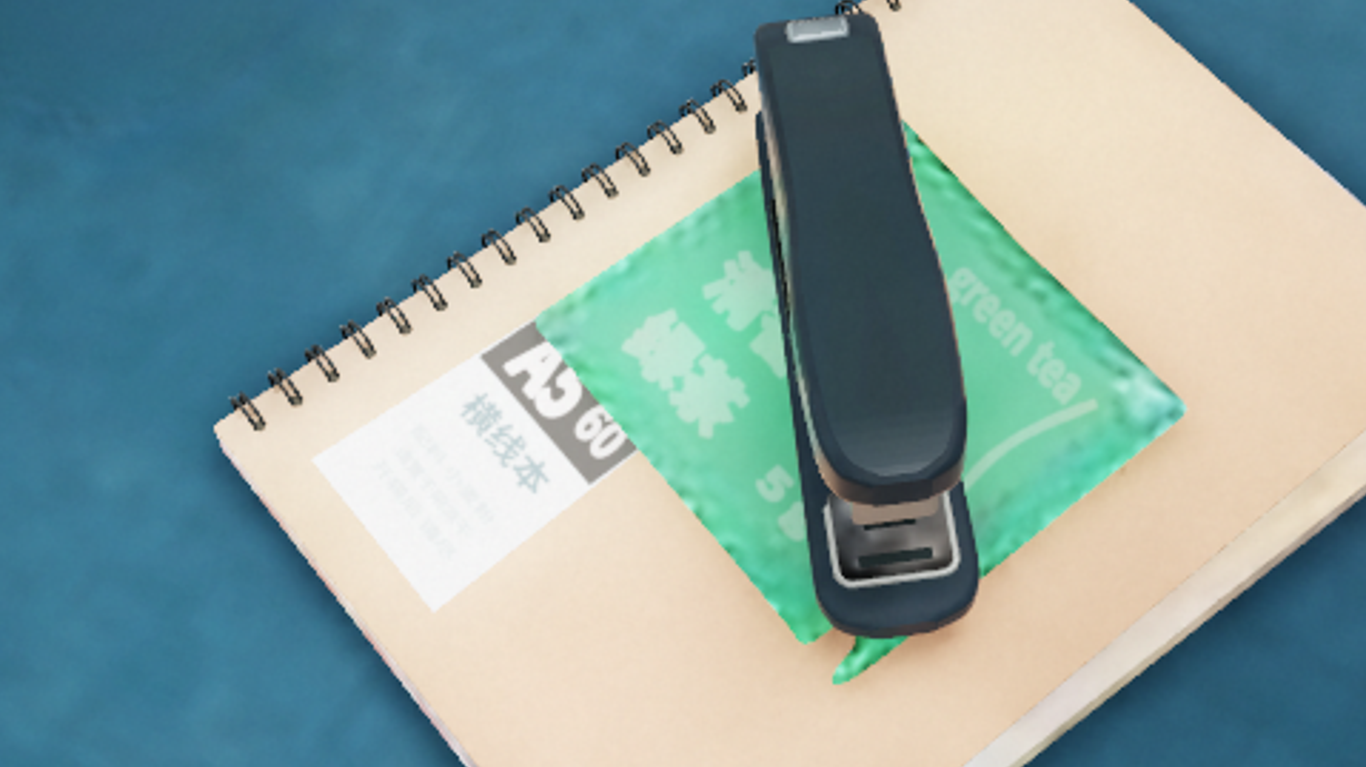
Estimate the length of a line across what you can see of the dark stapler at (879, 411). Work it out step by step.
Physical span ~ 12.4 cm
Endpoints: (828, 14), (908, 635)
Span in the image = sqrt((908 - 828)**2 + (635 - 14)**2) = 626 px
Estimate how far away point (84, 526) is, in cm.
49.3
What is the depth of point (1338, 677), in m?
0.476
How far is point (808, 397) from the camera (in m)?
0.440
